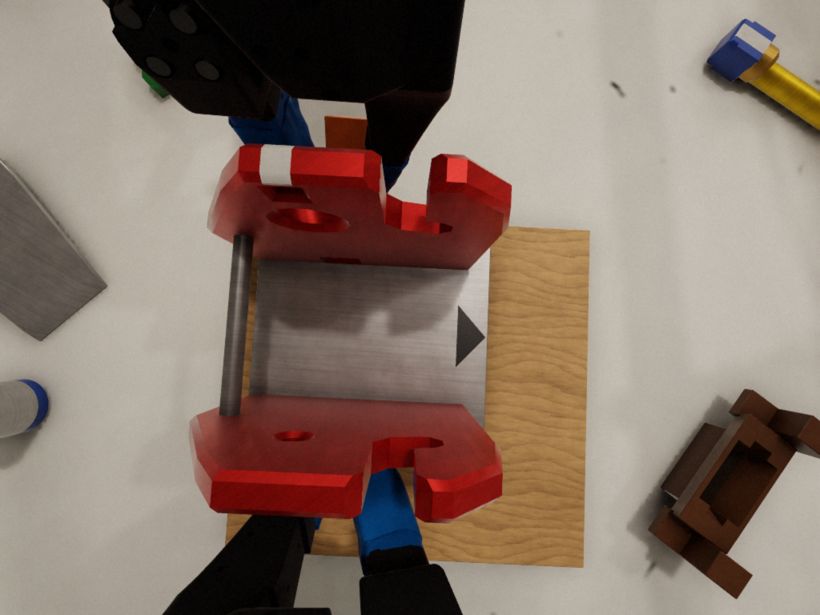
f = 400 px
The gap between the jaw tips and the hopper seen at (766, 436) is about 0.169 m.
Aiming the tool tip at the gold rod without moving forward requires 0.181 m to the right and 0.131 m up.
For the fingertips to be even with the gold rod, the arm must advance 0.123 m.
